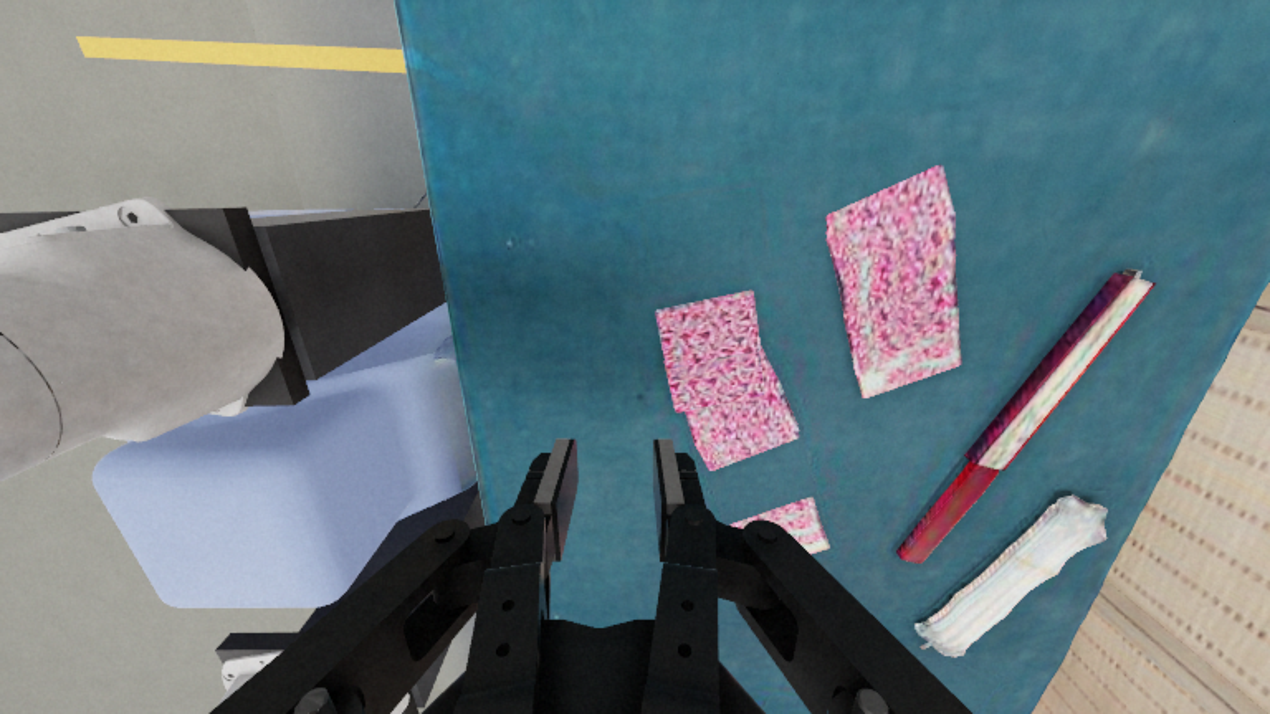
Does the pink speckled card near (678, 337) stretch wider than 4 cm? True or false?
True.
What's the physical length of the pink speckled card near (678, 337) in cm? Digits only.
8.7
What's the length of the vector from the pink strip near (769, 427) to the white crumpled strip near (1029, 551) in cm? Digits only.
31.9
